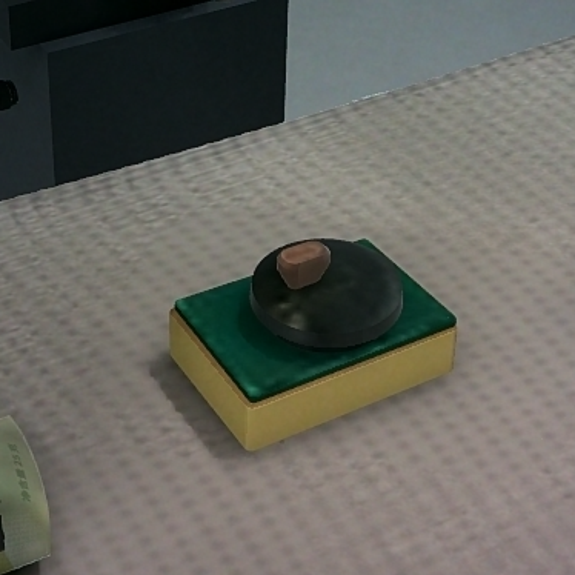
depth of the black lid @ <360, 300>
Roughly is fine. Reply in plain English. 76 cm, roughly.
4 cm: is the black lid @ <360, 300> wider than that? yes
